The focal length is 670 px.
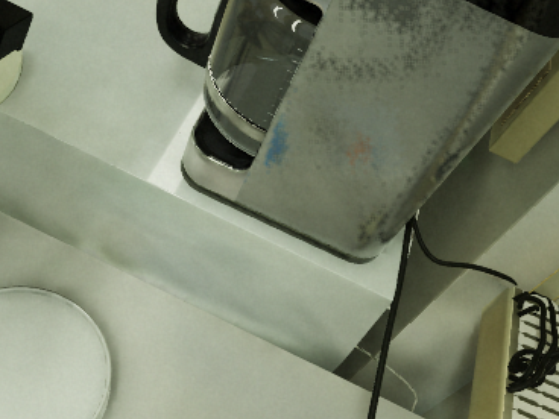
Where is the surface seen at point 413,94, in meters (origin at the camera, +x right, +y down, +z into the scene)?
(0.089, -0.077, 0.456)

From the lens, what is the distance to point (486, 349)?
2.112 ft

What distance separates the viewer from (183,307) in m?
0.678

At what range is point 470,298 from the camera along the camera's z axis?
2.268 ft

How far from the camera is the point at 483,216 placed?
68.1cm

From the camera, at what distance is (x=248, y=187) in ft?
1.885

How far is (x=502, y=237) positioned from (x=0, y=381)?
45.4 cm

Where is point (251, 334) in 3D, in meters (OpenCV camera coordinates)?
(-0.029, 0.127, 0.687)

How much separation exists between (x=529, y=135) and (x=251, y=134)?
10.06 inches

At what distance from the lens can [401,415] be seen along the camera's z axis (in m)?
0.692

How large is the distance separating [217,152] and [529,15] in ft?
0.893

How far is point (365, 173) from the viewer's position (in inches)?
20.58

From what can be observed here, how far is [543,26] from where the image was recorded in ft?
1.300

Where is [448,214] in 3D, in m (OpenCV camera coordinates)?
(0.194, 0.006, 0.792)

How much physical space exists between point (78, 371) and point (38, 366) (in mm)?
34

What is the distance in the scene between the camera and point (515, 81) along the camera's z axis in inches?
16.99
